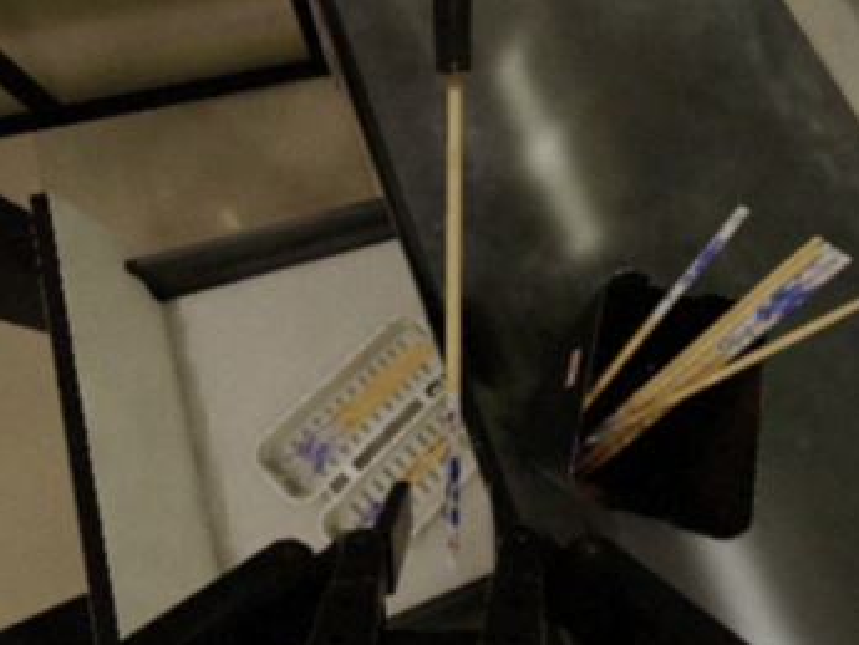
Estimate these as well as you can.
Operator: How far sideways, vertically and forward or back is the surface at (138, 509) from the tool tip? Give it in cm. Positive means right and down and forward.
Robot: -32.2, 11.8, 21.2
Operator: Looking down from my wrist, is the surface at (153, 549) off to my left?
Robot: yes
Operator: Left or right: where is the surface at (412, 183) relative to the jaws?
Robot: left
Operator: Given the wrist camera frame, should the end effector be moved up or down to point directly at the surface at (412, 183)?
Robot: up
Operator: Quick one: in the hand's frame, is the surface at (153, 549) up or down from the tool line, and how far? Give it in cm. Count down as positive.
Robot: 15.9
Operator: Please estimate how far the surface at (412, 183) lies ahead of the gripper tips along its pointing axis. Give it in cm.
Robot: 25.4
